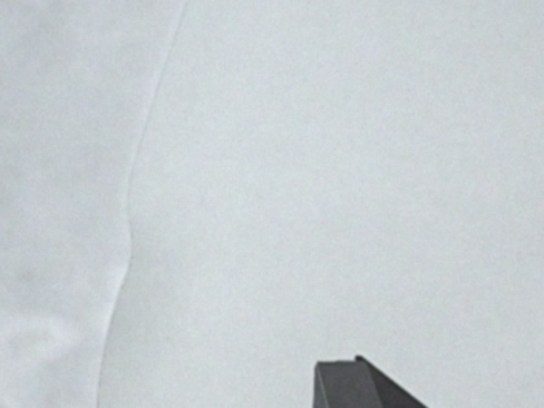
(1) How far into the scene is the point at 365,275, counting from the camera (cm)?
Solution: about 21.9cm
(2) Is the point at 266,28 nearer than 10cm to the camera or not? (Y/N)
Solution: N
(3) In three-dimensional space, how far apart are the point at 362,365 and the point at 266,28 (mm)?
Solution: about 85mm
